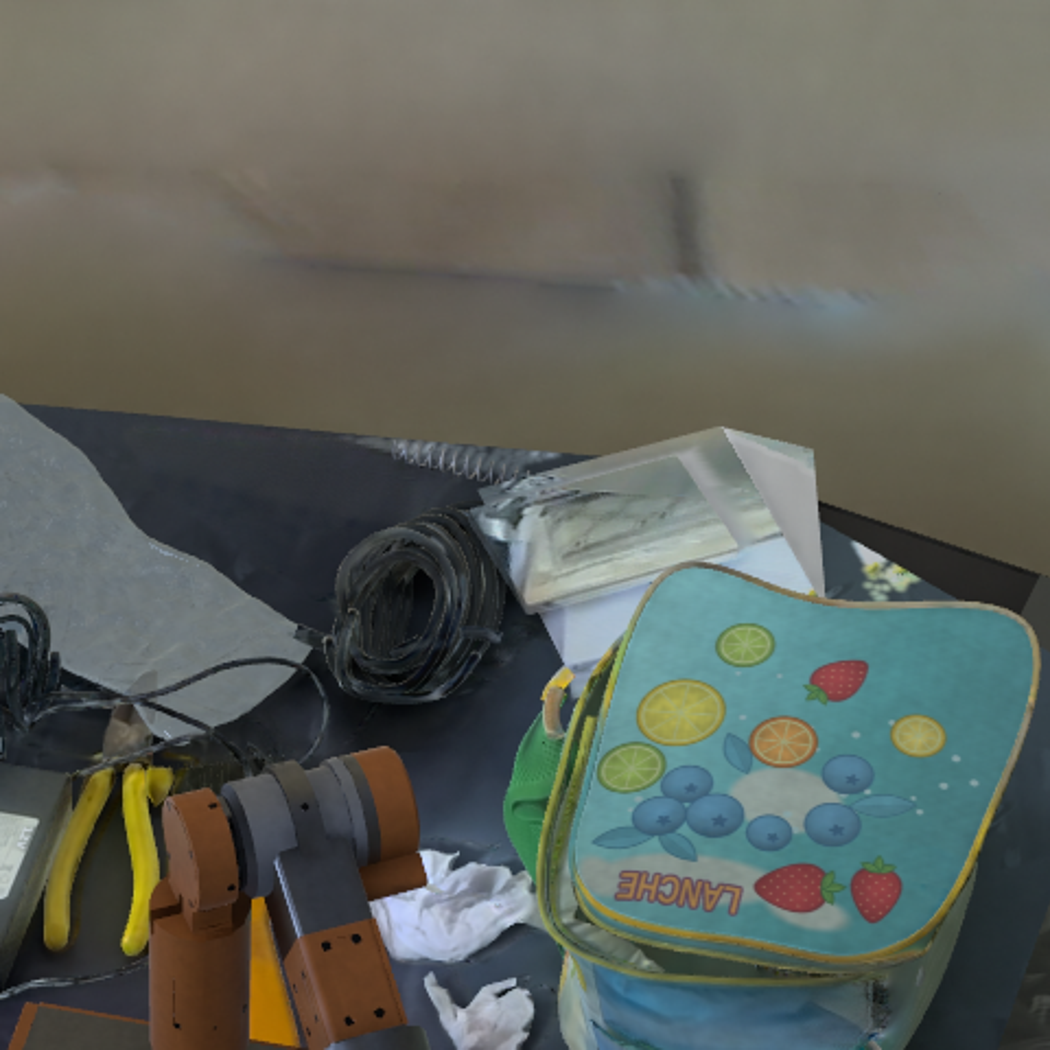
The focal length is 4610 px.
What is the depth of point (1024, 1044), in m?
2.28
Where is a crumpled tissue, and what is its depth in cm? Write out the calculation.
Location: (482, 1027)
Opposite edges: (437, 1010), (533, 1017)
Size in the image = √((533 - 437)² + (1017 - 1010)²) = 96 px
Physical size ≈ 4.7 cm
Distance = focal length × physical size / size in the image = 4610 × 4.7 / 96 = 225.7 cm
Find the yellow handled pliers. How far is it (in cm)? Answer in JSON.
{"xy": [101, 784], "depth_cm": 233.8}
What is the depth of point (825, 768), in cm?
221.1
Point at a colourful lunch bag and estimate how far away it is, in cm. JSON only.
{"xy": [766, 760], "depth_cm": 221.5}
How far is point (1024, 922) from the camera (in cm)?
233.9
